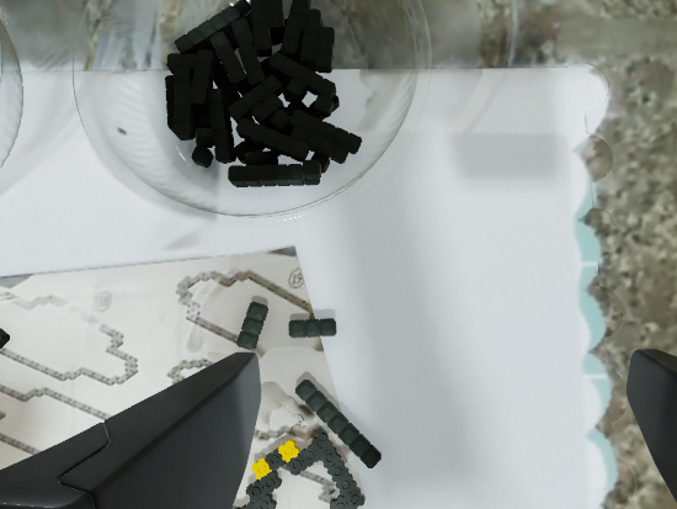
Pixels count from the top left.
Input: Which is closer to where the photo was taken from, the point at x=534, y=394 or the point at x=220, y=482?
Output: point at x=220, y=482
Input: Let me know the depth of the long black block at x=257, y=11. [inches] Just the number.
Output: 12.0
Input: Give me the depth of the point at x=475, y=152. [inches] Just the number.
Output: 11.7
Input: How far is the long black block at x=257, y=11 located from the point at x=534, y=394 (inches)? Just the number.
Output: 9.7
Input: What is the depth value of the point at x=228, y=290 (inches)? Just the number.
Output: 11.3
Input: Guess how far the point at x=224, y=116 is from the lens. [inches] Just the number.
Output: 11.7
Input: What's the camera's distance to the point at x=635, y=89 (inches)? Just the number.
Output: 11.8
